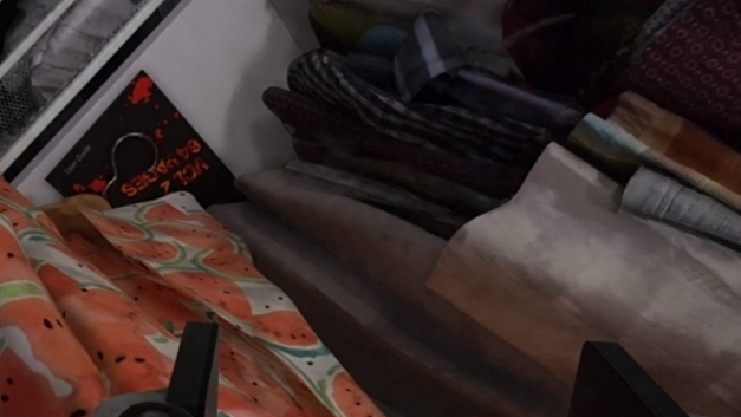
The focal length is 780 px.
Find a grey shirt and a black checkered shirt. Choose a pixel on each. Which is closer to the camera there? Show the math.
Grey shirt: at (643, 196), depth ≈ 42.5 cm
Black checkered shirt: at (493, 139), depth ≈ 58.7 cm
Compare the depths: 42.5 < 58.7
Answer: grey shirt
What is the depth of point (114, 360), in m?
0.38
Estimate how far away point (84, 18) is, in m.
1.03
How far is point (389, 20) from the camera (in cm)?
71.4
